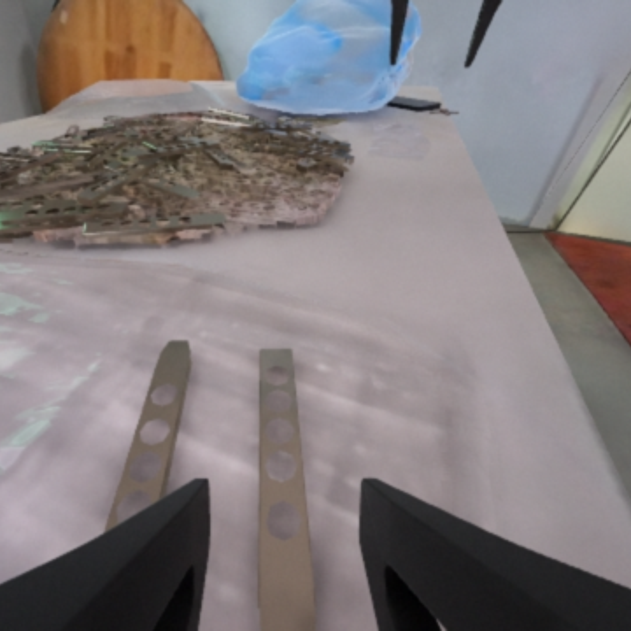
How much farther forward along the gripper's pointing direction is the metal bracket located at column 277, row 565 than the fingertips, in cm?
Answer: 3.3
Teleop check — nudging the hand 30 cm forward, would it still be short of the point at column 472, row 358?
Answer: Nope
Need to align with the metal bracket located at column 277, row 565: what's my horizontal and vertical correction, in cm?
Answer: 0.0 left, then 4.4 down
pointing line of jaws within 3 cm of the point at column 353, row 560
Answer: Nope
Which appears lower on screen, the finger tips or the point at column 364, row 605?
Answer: The point at column 364, row 605
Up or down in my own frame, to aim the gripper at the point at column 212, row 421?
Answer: down
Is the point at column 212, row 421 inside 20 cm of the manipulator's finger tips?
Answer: Yep
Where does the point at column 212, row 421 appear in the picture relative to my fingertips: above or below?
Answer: Above
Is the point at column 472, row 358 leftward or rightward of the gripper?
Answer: right
